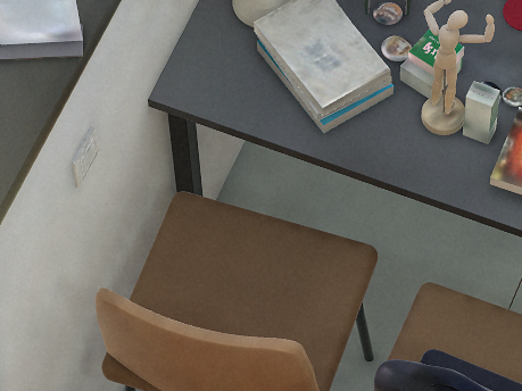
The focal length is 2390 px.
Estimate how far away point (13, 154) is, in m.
3.950
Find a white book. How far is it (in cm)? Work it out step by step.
Location: (311, 55)
Endpoints: (290, 75), (353, 25)
Span in the image = sqrt((353 - 290)^2 + (75 - 25)^2) = 80 px
Real span ≈ 15.7 cm
Depth = focal length * real span / span in the image = 2390 * 15.7 / 80 = 469.0 cm
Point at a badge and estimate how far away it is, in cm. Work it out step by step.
Location: (384, 13)
Endpoints: (373, 13), (402, 13)
Span in the image = 402 - 373 = 29 px
Real span ≈ 5.7 cm
Depth = focal length * real span / span in the image = 2390 * 5.7 / 29 = 469.8 cm
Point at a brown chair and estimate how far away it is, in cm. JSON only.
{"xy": [281, 342], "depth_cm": 412.5}
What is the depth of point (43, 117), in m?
3.985
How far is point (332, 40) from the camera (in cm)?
448.9
